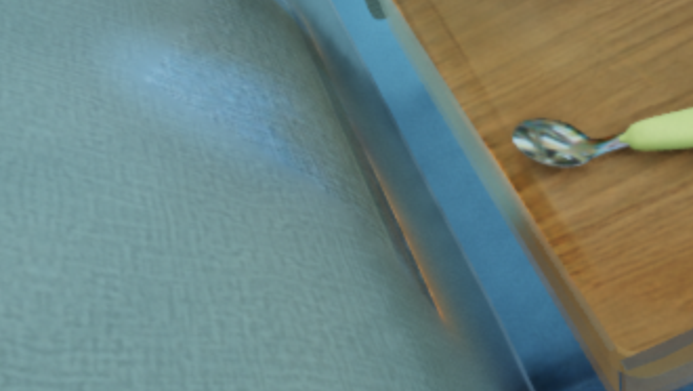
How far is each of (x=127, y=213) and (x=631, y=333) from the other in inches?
9.20

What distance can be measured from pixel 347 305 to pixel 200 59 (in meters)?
0.199

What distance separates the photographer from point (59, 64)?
1.262 feet

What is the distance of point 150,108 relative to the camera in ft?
1.241

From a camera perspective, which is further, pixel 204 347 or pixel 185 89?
pixel 185 89

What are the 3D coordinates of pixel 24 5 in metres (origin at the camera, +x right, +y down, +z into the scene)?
(-0.203, -0.119, 0.414)

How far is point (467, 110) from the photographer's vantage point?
1.239ft

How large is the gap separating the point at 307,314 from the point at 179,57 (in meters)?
0.202

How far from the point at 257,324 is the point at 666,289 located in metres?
0.176

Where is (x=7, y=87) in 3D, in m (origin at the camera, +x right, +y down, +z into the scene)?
(-0.185, -0.059, 0.357)

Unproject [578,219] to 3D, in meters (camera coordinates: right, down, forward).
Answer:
(0.108, 0.012, 0.319)

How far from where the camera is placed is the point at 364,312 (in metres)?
0.313

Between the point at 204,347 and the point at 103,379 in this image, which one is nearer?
the point at 103,379

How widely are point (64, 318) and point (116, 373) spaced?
0.111 feet

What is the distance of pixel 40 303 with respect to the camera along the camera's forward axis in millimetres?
272

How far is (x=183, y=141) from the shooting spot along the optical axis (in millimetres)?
365

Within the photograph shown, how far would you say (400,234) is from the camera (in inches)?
15.99

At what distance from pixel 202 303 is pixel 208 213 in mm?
55

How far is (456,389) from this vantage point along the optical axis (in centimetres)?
32.3

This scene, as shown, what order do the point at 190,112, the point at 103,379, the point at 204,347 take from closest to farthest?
1. the point at 103,379
2. the point at 204,347
3. the point at 190,112

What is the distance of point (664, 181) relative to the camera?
315 millimetres

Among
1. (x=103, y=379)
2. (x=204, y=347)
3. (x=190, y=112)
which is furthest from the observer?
(x=190, y=112)
